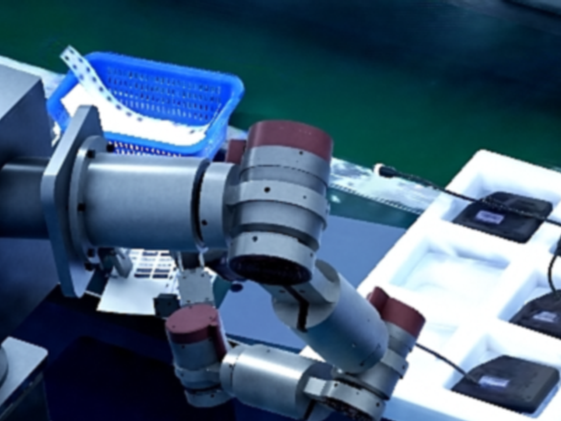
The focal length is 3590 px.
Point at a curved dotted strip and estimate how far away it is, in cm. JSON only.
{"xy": [94, 88], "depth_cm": 497.1}
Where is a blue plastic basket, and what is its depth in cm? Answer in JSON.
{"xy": [216, 133], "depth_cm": 482.6}
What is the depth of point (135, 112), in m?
4.991
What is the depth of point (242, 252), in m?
3.799
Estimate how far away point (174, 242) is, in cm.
385.4
